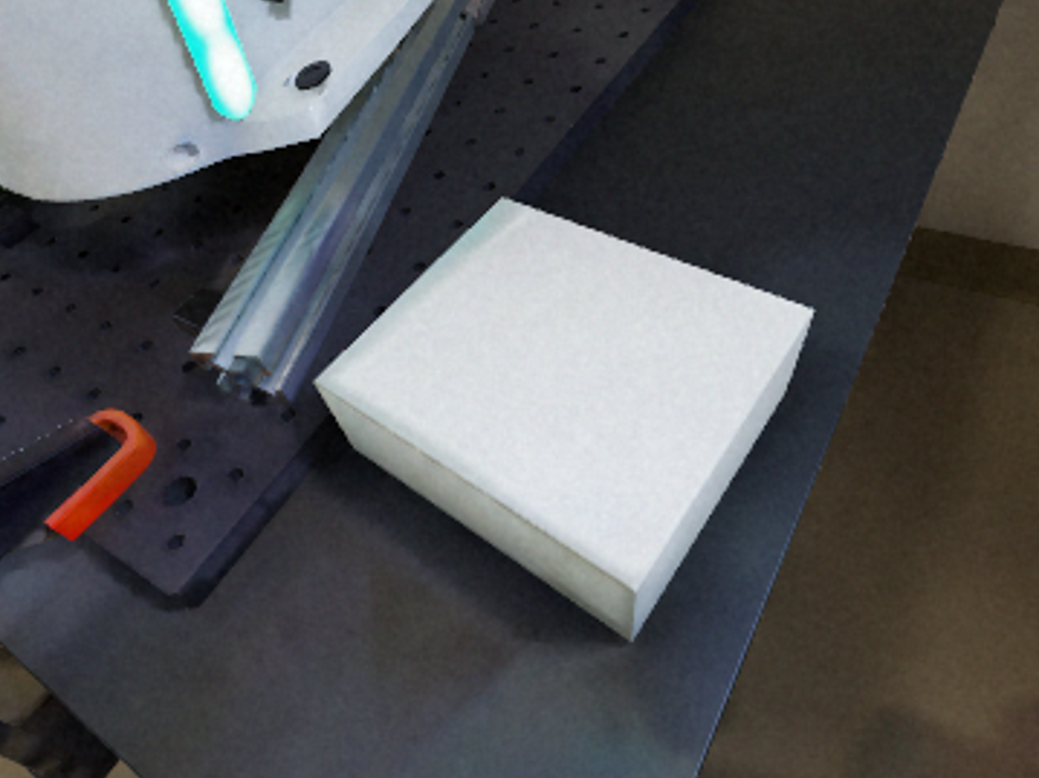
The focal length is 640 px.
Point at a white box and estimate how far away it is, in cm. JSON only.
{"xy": [591, 412], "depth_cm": 15.9}
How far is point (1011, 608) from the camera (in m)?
0.86
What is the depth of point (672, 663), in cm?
15.8
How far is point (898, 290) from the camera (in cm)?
118.5
